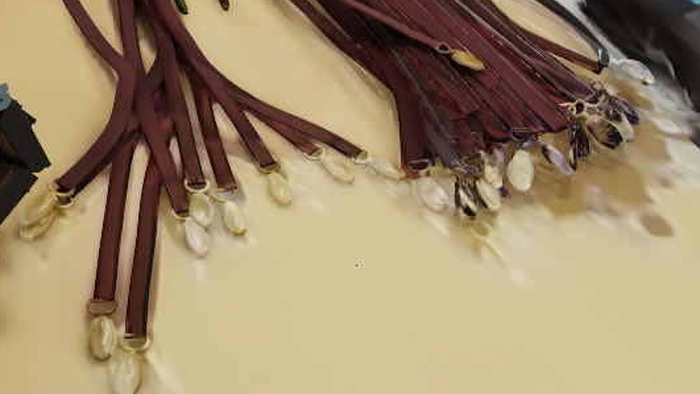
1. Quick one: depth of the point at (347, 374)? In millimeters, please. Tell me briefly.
The point at (347, 374) sits 620 millimetres from the camera.
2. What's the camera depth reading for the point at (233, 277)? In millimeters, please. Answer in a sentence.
In this image, the depth of the point at (233, 277) is roughly 659 millimetres.
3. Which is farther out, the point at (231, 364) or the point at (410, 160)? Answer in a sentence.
Comparing the point at (231, 364) with the point at (410, 160), the object at greater depth is the point at (410, 160).
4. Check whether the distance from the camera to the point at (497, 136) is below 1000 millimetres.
Yep.
